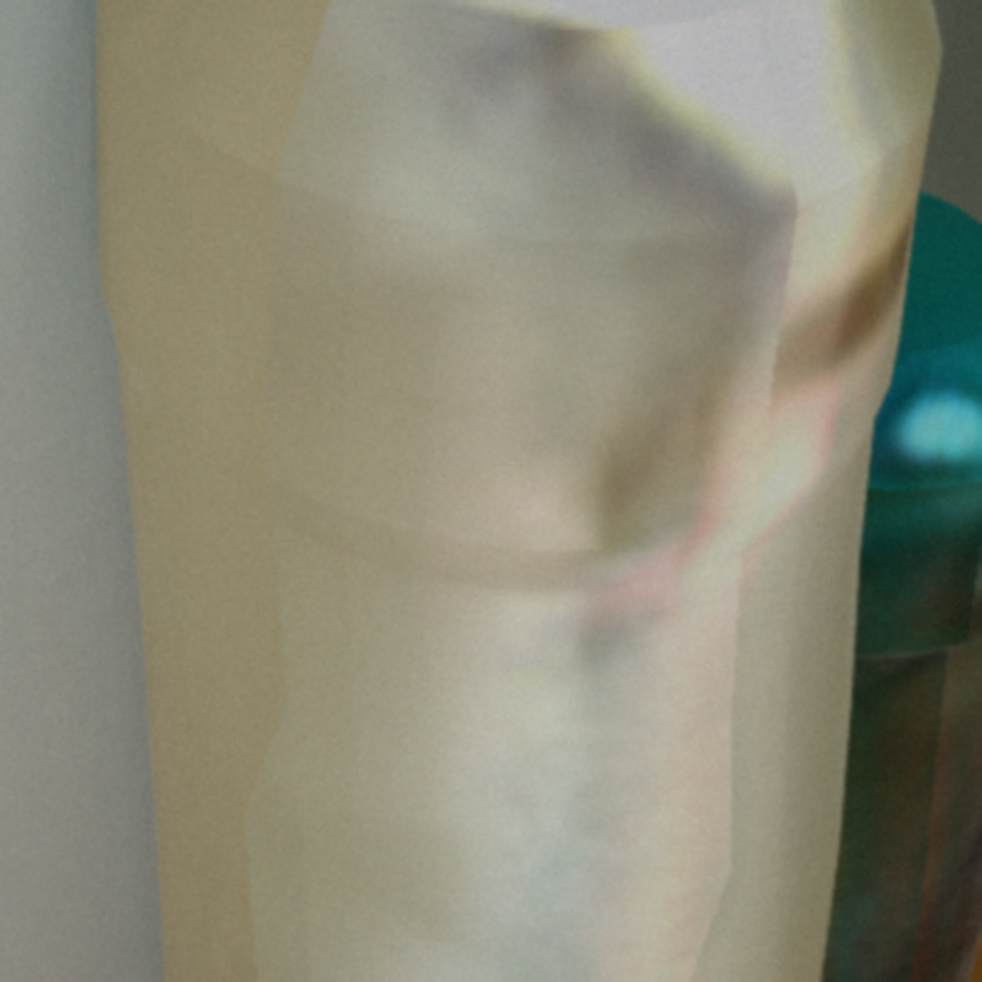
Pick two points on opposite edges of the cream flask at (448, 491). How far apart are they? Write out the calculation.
Actual size ≈ 6.3 cm
Endpoints: (130, 491), (866, 491)
Size in the image = 866 - 130 = 736 px
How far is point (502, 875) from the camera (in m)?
0.224
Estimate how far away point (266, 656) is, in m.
0.220
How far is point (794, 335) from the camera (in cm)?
19.5
